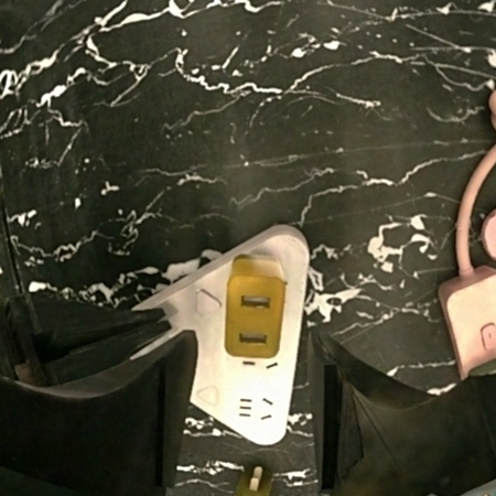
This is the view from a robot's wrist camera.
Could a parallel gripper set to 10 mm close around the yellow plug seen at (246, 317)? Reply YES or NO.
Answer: NO
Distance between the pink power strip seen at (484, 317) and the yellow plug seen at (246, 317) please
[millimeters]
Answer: 144 mm
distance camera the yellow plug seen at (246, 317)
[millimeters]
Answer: 158 mm
